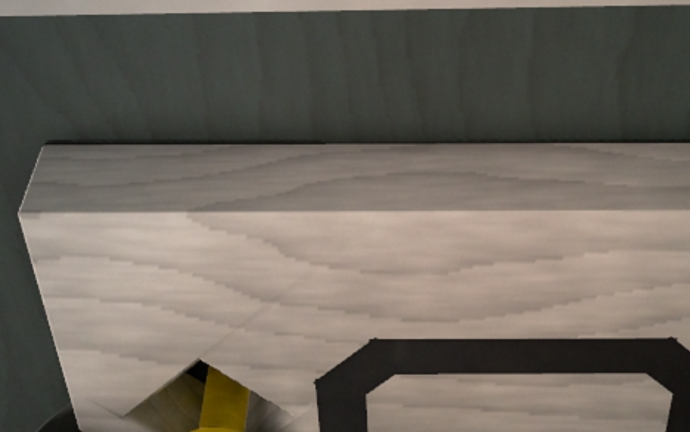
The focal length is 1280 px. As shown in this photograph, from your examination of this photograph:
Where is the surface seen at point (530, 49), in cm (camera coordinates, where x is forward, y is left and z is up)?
(10.8, -1.6, 1.4)

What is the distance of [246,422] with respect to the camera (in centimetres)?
13.0

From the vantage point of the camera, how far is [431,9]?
0.347 ft

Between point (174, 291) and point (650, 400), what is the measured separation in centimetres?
4.6

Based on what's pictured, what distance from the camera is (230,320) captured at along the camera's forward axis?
116 millimetres

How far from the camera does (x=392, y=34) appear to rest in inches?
4.23

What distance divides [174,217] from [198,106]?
0.011 meters

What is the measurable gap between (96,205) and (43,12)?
0.016 m

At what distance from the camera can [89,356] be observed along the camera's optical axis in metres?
0.120

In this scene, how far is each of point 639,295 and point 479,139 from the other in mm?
20

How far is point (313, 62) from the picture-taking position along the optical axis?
11.0cm

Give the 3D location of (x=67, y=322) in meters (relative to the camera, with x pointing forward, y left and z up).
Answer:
(0.117, 0.025, -0.010)

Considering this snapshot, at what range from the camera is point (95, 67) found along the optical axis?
0.111m

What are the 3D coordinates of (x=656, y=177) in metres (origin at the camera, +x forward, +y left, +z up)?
(0.109, -0.027, 0.003)

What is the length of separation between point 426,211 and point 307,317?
16 millimetres

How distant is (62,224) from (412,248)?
1.16 inches

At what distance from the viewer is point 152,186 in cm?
11.1

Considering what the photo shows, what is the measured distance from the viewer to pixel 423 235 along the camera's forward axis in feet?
0.355
